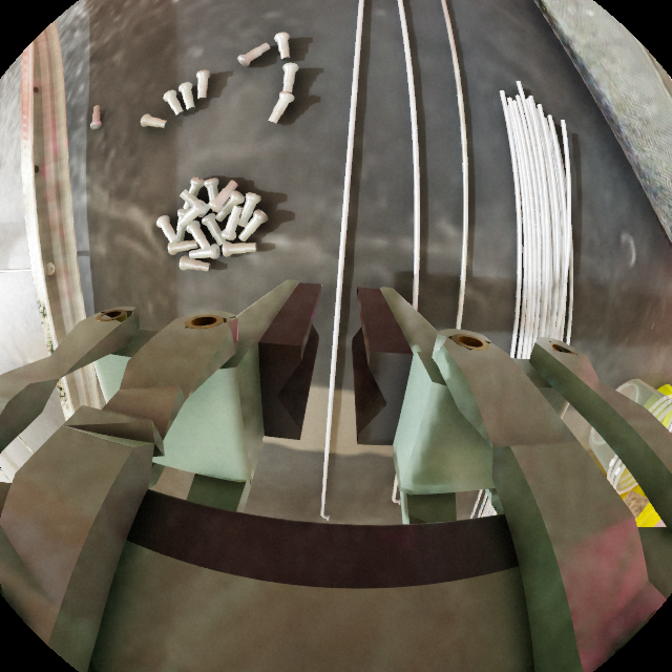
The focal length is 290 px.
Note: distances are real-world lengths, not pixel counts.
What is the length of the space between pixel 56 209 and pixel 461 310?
0.202m

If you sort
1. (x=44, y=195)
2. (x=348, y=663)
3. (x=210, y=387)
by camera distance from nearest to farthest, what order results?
(x=348, y=663), (x=210, y=387), (x=44, y=195)

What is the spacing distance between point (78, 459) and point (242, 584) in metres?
0.014

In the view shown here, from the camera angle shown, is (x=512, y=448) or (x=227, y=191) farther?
(x=227, y=191)

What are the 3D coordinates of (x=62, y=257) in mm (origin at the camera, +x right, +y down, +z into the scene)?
(-139, -40, 98)

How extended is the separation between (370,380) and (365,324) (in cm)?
1.4

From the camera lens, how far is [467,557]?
1.5cm

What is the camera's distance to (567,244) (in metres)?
0.097

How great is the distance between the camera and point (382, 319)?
0.065m

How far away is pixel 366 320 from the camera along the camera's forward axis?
6.3cm

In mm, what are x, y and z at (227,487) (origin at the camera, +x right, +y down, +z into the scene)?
(-19, 27, 45)

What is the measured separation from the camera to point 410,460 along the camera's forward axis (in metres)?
0.044

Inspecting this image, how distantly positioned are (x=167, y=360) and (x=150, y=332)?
0.073 feet

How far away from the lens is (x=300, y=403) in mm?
62

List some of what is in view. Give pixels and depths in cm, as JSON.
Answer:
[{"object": "spoke", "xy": [345, 207], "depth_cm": 10.2}]

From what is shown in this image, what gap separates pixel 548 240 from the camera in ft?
0.323

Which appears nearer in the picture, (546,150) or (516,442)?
(516,442)

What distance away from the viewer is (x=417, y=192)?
0.099 m
